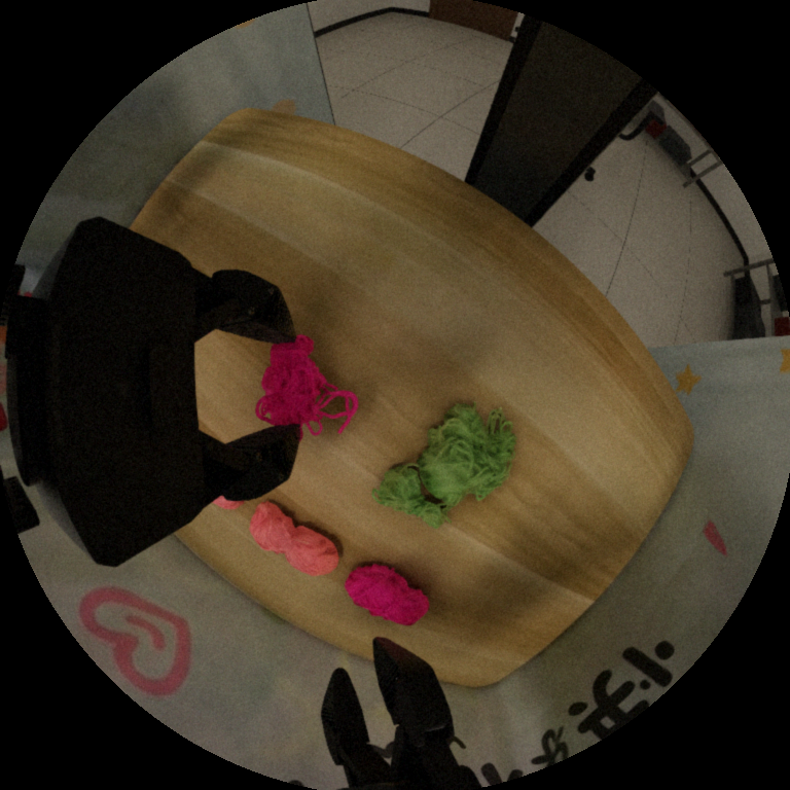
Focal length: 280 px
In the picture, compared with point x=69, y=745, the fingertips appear higher.
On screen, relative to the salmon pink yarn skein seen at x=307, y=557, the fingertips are higher.
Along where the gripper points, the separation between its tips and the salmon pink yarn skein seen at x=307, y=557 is 24 millimeters.
